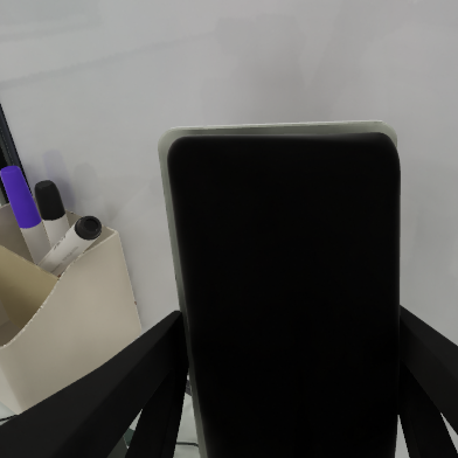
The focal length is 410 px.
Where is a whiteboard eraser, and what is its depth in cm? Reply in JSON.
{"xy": [311, 201], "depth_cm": 8.1}
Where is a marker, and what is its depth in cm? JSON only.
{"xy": [43, 195], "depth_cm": 30.7}
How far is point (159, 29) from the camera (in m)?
0.21
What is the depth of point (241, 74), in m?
0.20
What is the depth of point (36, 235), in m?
0.35
